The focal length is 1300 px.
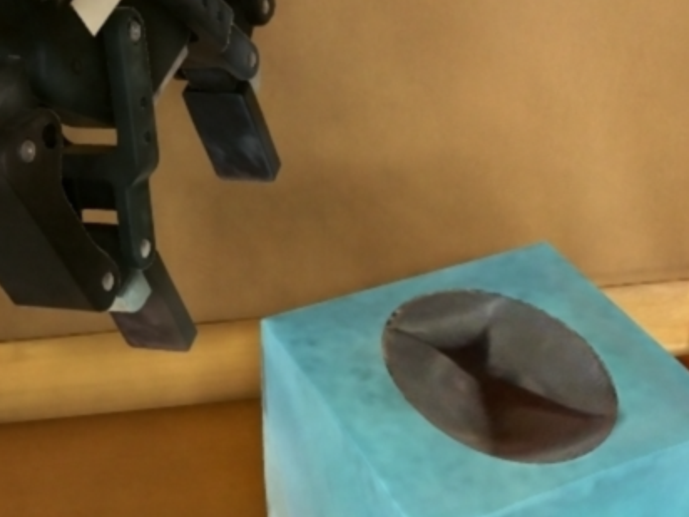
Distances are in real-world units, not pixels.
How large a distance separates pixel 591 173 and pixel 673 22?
0.07 m

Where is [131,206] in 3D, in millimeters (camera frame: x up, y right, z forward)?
(13, -55, 340)

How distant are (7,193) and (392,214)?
27.9 centimetres

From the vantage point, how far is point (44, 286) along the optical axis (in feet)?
1.07

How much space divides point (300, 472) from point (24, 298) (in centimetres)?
12.6

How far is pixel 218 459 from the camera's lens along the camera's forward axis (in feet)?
1.83

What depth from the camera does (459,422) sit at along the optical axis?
39.4 cm

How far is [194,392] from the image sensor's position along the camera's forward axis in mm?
585

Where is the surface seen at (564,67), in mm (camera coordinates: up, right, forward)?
(79, 91, 538)

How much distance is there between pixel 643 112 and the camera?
55.3 cm

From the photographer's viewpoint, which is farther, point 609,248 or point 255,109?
point 609,248

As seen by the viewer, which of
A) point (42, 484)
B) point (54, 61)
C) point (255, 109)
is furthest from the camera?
point (42, 484)

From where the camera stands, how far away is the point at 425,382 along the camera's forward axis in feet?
1.32

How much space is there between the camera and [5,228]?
310 millimetres

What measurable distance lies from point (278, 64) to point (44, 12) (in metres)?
0.22

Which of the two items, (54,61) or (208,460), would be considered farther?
(208,460)

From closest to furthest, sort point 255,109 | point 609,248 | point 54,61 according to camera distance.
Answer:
point 54,61, point 255,109, point 609,248

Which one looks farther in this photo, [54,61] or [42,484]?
[42,484]

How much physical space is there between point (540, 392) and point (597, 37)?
0.19 metres

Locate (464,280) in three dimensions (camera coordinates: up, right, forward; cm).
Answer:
(-0.7, 4.1, 44.5)

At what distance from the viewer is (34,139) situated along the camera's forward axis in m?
0.30

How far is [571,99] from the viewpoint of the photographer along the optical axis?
0.55 m

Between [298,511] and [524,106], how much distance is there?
0.676 feet
